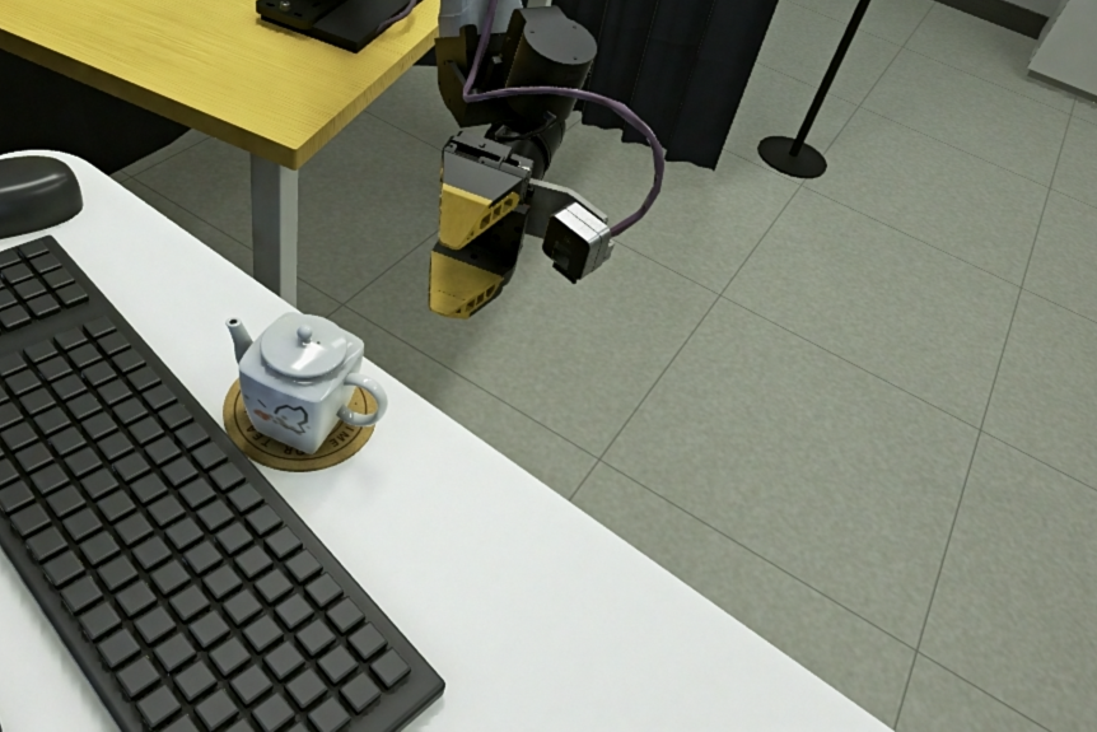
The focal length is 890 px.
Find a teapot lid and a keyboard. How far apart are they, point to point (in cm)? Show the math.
Teapot lid: pixel (322, 346), depth ≈ 53.2 cm
Keyboard: pixel (83, 418), depth ≈ 54.1 cm
Difference in the image plane ≈ 15.3 cm
Depth difference = 54.1 - 53.2 = 0.9 cm
Total distance = √(difference in the image plane² + depth difference²) = √(15.3² + 0.9²) = 15.3 cm
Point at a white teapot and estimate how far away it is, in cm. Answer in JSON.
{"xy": [292, 409], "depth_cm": 52.8}
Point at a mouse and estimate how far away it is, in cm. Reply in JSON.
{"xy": [12, 205], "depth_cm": 65.3}
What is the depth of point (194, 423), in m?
0.551
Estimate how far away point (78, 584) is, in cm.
46.6
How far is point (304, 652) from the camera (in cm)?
46.6
